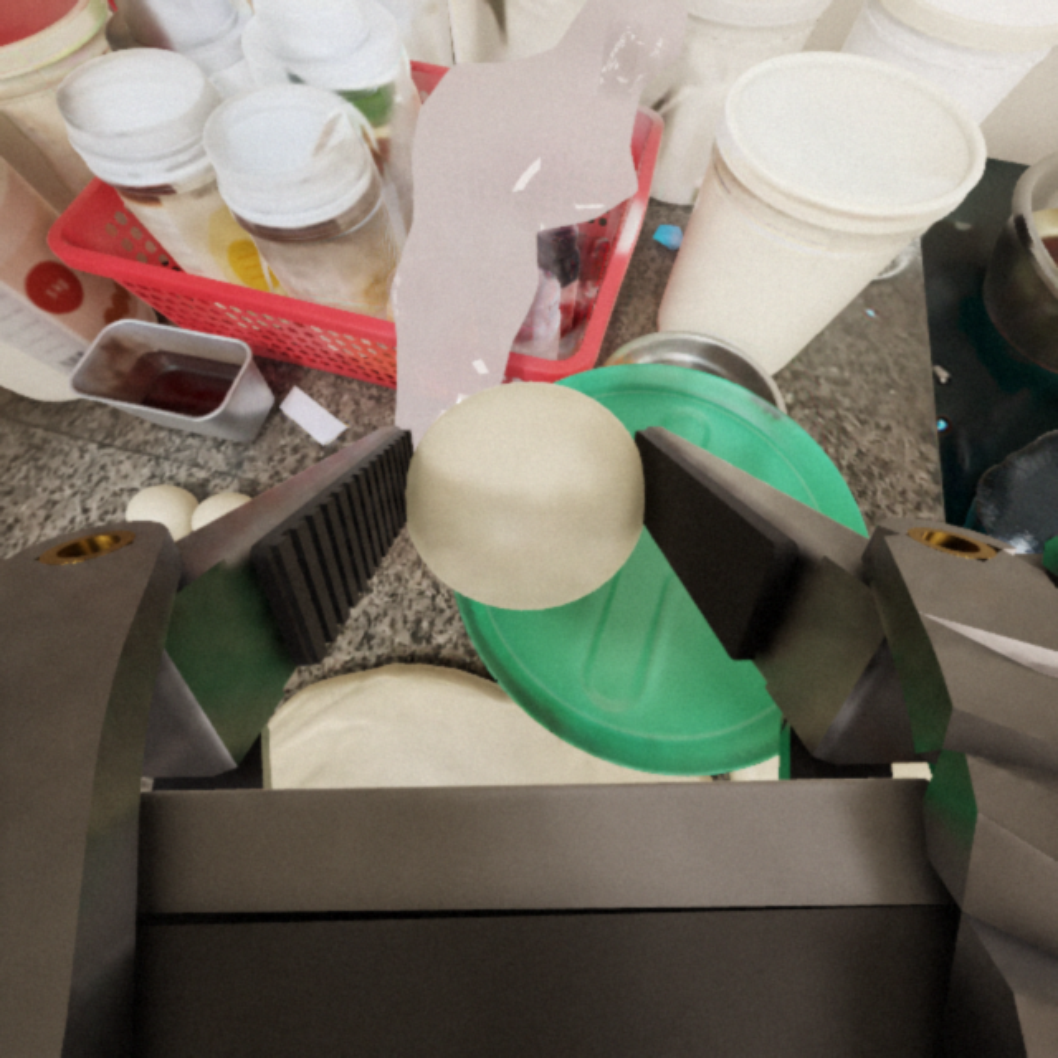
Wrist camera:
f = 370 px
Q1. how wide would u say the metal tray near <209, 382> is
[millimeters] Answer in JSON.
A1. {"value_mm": 94}

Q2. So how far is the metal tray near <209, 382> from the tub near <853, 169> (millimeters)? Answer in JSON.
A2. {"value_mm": 569}

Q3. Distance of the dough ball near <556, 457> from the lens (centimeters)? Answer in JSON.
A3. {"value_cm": 8.2}

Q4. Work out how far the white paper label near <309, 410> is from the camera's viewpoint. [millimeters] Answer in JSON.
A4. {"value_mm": 387}

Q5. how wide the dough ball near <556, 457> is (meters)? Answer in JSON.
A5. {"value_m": 0.058}

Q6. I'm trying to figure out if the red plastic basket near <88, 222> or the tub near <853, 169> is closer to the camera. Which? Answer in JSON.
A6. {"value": "tub"}

